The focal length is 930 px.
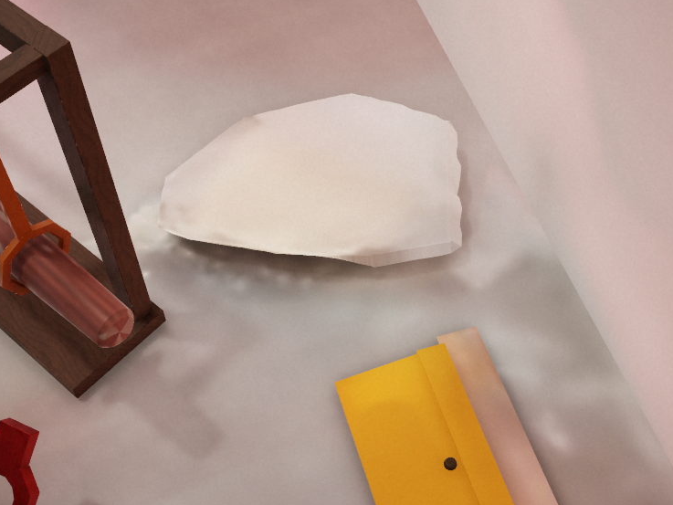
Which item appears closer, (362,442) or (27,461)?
(27,461)

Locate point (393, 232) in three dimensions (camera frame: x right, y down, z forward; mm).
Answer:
(44, -16, 720)

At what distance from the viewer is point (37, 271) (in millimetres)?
560

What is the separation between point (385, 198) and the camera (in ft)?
2.391

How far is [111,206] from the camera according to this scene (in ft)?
1.947

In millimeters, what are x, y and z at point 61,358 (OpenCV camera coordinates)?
(-201, 77, 678)

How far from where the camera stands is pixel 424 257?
72.9 centimetres

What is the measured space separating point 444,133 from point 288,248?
0.162 m

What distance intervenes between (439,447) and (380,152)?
0.787 feet

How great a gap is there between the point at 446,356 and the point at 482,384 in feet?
0.108

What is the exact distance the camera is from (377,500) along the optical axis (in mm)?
625

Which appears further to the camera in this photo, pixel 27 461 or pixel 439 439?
pixel 439 439

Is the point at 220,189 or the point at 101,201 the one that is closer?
the point at 101,201

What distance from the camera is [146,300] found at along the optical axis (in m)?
0.689

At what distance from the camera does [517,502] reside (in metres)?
0.625

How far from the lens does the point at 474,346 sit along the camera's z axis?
69.5 cm

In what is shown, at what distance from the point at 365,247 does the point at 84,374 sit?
229 millimetres
